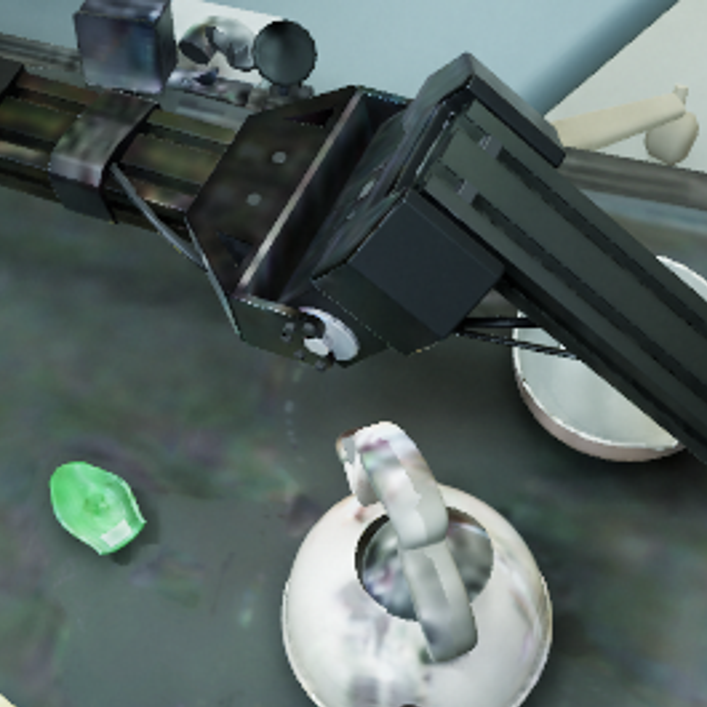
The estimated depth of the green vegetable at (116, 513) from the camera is 96.5 cm.
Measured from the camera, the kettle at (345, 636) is 87.7 cm away.
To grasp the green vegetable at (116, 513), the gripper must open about 3.7 cm.
